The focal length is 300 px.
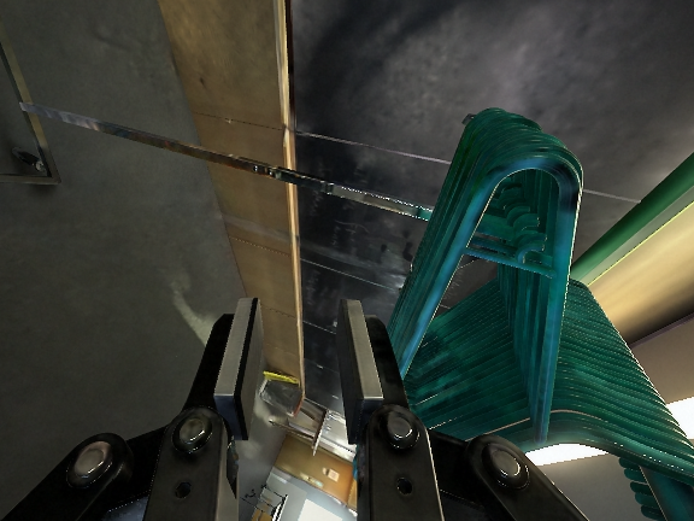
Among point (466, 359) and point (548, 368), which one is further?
point (466, 359)

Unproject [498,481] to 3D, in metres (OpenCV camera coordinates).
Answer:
(0.026, 0.040, 0.058)

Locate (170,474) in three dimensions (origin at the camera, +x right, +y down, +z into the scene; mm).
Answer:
(-32, 39, 49)

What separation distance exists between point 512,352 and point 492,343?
0.037m

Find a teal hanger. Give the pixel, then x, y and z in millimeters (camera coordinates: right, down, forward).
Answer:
[564, 175], at (104, -42, 166)

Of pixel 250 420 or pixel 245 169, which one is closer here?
pixel 250 420

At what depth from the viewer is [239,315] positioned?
8.6cm

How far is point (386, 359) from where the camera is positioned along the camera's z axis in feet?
0.275

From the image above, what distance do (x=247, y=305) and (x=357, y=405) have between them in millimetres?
43

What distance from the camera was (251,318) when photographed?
85mm

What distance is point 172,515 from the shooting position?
0.045 m

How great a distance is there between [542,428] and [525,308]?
0.093 metres

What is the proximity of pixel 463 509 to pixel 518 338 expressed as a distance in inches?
11.62

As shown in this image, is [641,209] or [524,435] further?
[641,209]

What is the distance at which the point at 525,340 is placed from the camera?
11.42 inches

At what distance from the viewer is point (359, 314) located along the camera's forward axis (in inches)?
3.62

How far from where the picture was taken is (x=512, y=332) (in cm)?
36.3

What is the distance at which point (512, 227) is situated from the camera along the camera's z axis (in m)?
0.228
